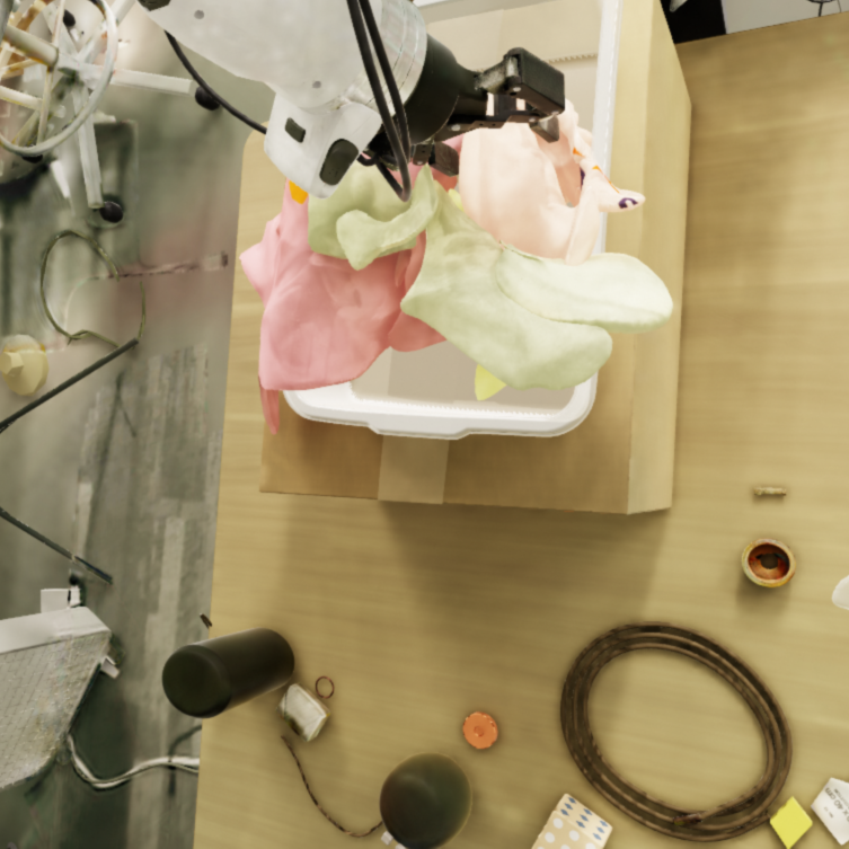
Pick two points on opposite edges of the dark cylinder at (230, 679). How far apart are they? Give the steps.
Real size ≈ 8.7 cm
Endpoints: (219, 637), (237, 706)
Apparent size = √((237 − 219)² + (706 − 637)²) = 71 px
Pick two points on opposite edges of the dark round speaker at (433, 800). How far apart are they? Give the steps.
Real size ≈ 10.8 cm
Endpoints: (378, 800), (472, 800)
Apparent size = 472 − 378 = 94 px
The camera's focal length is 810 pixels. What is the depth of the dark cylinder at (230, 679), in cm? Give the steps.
Depth = focal length × real size / apparent size = 810 × 8.7 / 71 = 99.3 cm
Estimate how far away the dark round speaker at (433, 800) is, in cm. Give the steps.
Depth = focal length × real size / apparent size = 810 × 10.8 / 94 = 93.1 cm
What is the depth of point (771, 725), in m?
0.80
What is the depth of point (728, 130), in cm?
87.9
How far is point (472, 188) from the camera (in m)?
0.64
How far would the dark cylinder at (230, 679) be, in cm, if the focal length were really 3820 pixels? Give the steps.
Depth = focal length × real size / apparent size = 3820 × 8.7 / 71 = 468.1 cm
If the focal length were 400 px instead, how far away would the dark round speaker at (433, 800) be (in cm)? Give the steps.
Depth = focal length × real size / apparent size = 400 × 10.8 / 94 = 46.0 cm
